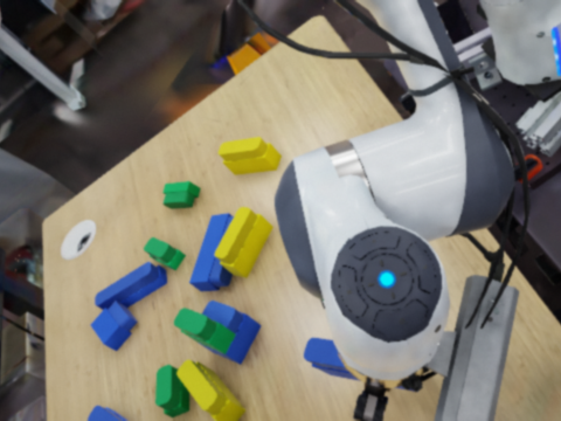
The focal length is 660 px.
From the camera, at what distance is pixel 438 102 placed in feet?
1.562

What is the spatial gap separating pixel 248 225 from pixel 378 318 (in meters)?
0.639

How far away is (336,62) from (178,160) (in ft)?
1.208

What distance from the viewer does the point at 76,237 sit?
54.13 inches

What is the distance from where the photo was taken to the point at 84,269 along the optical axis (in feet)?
4.266

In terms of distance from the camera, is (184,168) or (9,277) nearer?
(184,168)

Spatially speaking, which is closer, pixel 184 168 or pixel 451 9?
pixel 451 9

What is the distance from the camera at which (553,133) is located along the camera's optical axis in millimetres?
883

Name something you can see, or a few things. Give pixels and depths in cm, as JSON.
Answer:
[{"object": "yellow block", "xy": [235, 248], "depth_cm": 102.0}, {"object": "green block", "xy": [186, 192], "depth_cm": 121.1}]

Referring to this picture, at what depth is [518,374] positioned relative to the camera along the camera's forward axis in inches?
28.59

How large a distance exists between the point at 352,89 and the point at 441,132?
2.306 ft

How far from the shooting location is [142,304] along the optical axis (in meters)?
1.148

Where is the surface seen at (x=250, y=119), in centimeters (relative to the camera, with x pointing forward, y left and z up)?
(127.6, 5.7, 17.3)

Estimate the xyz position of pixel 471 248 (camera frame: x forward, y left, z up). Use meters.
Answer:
(0.848, -0.247, -0.049)

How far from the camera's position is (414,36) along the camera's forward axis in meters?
0.463

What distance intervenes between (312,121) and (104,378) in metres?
0.556

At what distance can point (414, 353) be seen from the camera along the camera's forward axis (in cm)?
43.5
